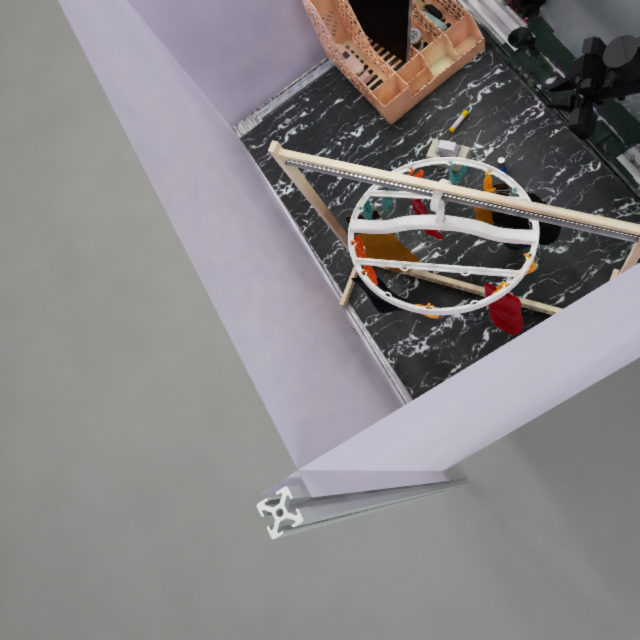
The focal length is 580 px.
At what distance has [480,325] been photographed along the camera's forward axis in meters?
1.42

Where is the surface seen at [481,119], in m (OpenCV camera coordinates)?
(0.430, -0.534, 1.549)

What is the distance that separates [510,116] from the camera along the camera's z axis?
1.52 metres

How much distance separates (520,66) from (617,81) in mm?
539

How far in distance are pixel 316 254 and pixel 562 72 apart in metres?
0.80

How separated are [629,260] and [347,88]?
1.08 meters

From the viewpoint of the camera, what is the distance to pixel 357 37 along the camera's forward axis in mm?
1640

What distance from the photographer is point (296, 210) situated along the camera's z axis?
5.443 feet

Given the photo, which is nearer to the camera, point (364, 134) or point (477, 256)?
point (477, 256)

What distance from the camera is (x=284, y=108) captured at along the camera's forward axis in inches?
69.11

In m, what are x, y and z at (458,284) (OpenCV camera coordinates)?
(0.338, -0.087, 1.416)

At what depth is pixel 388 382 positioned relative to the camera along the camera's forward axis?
1467 mm

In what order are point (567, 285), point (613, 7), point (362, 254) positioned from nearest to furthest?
point (362, 254) < point (567, 285) < point (613, 7)

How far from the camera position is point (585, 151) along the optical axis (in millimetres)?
1442

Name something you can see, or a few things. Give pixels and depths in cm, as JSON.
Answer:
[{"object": "orange storage organizer", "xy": [396, 91], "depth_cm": 162.5}, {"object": "wooden rack", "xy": [573, 220], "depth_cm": 83.0}, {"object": "red sock", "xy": [506, 316], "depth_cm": 119.1}, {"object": "white round hanger", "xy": [415, 223], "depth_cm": 101.8}]

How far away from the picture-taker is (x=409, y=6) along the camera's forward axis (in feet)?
4.67

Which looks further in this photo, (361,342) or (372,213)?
(361,342)

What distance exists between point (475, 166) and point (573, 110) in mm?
233
